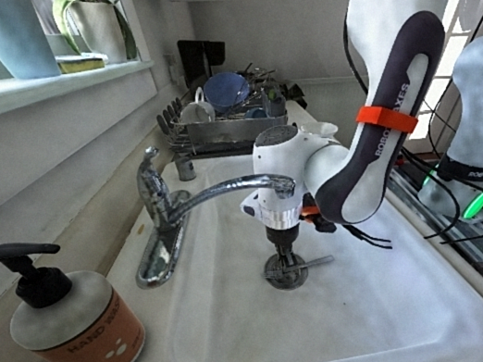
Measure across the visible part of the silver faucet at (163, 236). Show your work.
Real size ≈ 15.3 cm
Opposite edges: (158, 286), (168, 193)
Apparent size = √((168 − 158)² + (286 − 193)²) = 94 px
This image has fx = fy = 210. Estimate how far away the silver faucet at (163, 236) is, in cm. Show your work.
Distance = focal length × real size / apparent size = 210 × 15.3 / 94 = 34.2 cm
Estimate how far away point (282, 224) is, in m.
0.391
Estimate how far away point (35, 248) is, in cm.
14.4
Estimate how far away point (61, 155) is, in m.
0.319
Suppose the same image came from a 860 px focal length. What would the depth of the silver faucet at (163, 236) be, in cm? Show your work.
Distance = focal length × real size / apparent size = 860 × 15.3 / 94 = 140.0 cm
